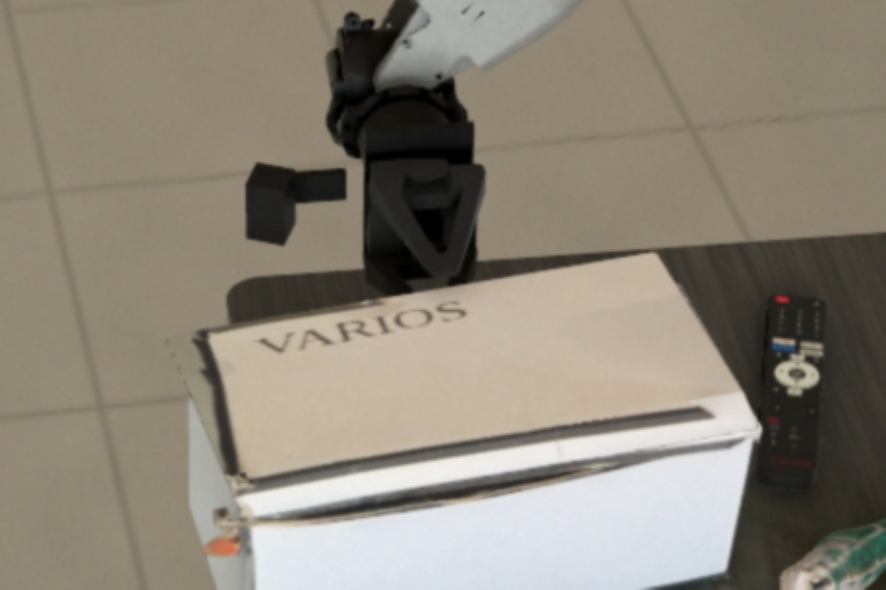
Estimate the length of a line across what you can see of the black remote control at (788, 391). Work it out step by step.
True size ≈ 3.8 cm
Edges: (760, 390), (822, 394)
Size in pixels = √((822 - 760)² + (394 - 390)²) = 62 px
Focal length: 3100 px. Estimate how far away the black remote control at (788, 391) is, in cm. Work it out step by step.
Depth = focal length · true size / size in pixels = 3100 · 3.8 / 62 = 190.0 cm
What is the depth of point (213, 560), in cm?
175.7
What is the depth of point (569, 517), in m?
1.70
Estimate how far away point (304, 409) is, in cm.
169.6
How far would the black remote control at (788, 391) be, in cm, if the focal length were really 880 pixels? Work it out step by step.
Depth = focal length · true size / size in pixels = 880 · 3.8 / 62 = 53.9 cm
